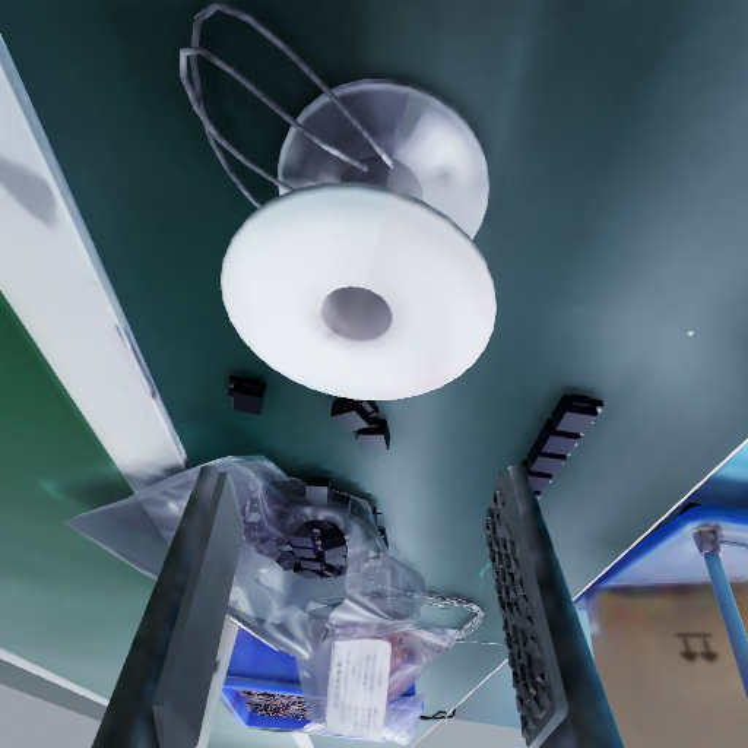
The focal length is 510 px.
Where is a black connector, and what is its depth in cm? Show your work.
Pixel: (551, 462)
Edge pixels: (527, 453), (560, 465)
Apparent size = sqrt((560 - 527)^2 + (465 - 453)^2) = 35 px
Actual size: about 1.7 cm
Distance from the camera = focal length * actual size / apparent size = 510 * 1.7 / 35 = 24.8 cm
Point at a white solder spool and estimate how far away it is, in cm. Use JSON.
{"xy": [371, 228], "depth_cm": 11.0}
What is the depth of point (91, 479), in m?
0.361
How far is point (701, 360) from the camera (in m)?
0.210
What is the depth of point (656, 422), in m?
0.243
